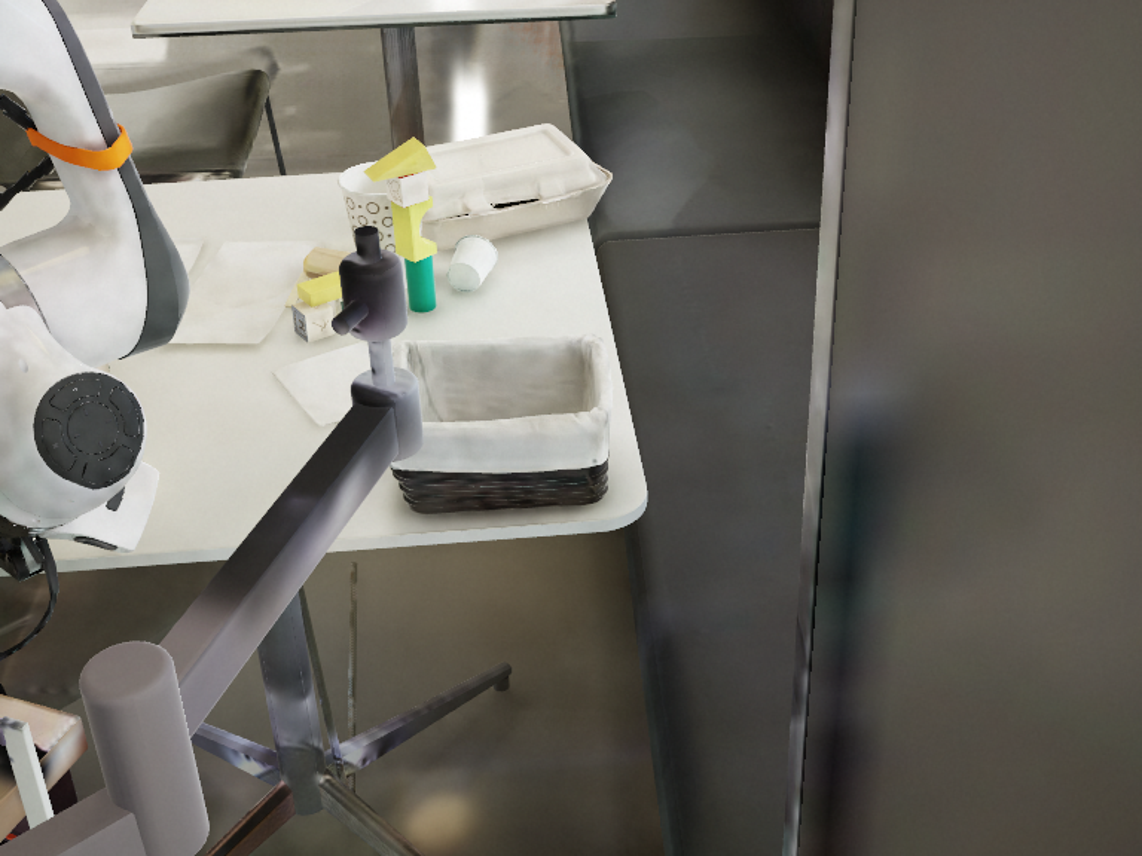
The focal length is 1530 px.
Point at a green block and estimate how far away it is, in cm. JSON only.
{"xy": [420, 299], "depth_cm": 153.4}
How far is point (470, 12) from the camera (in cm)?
239.6
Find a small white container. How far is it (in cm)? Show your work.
Location: (469, 256)
Edge pixels: (451, 285), (487, 239)
Span in pixels = sqrt((487 - 451)^2 + (285 - 239)^2) = 58 px
Actual span ≈ 6.1 cm
Distance = focal length * actual span / span in pixels = 1530 * 6.1 / 58 = 160.9 cm
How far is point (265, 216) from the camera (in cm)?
175.9
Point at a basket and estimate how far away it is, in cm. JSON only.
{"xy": [524, 412], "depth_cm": 133.5}
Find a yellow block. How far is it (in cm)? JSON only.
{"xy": [332, 286], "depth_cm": 150.0}
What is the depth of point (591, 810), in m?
1.947
